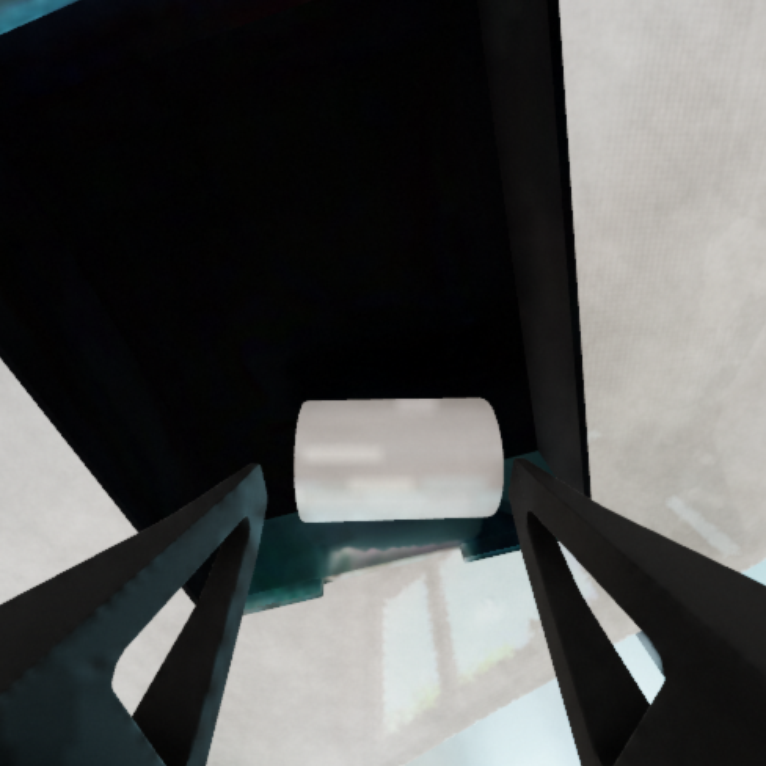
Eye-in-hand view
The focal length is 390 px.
Please, the length of the white roll at pixel x=388, y=462, in cm? A rough figure will do. Answer in JSON. -> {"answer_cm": 6}
The white roll at pixel x=388, y=462 — depth, in cm? A rough figure will do. Answer in JSON. -> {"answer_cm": 11}
7 cm wide hole, the white roll at pixel x=388, y=462 pass or not
Answer in JSON. -> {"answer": true}
